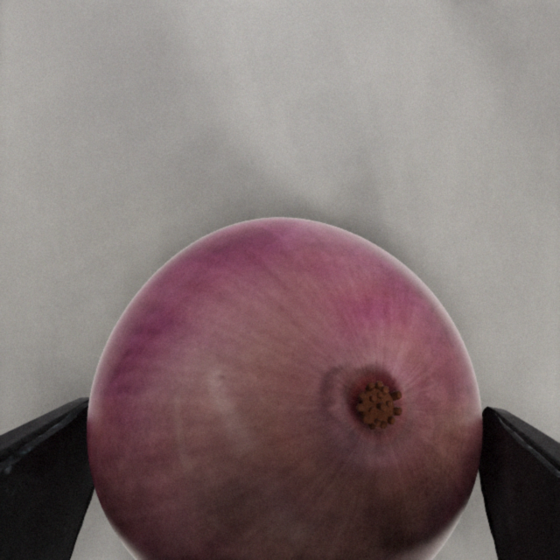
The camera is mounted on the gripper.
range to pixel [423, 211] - 7 inches.
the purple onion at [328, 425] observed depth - 4 inches.
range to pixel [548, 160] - 6 inches.
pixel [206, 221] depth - 7 inches.
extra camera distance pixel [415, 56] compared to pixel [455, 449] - 2 inches.
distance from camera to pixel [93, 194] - 7 inches.
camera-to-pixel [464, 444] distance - 5 inches.
